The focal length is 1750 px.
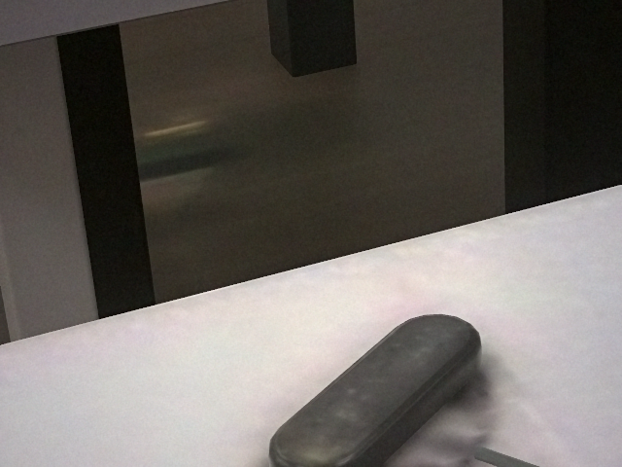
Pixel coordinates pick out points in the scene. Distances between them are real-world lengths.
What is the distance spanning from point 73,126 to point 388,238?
57.1 cm

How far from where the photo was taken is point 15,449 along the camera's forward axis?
413 millimetres

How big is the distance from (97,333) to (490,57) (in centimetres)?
185.0

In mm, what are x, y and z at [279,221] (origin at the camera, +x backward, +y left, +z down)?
(-1930, 35, -13)

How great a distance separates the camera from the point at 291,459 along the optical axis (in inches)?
15.09

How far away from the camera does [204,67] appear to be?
7.535 feet

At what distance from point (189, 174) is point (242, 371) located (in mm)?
1614

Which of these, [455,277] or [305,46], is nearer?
[455,277]

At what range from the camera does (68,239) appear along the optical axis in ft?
2.670

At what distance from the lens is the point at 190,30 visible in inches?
94.70

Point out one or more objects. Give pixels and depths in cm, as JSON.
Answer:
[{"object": "dark grey rounded bar", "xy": [329, 427], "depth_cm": 39.2}]

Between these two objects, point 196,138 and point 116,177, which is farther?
point 196,138

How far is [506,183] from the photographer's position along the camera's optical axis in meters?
1.662

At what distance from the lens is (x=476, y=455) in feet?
1.290

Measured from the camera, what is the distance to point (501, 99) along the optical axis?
215.6 cm

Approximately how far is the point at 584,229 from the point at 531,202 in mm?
1142

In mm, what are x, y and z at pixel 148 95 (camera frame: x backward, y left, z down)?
(-2233, 208, -176)

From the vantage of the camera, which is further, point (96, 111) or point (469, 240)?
point (96, 111)
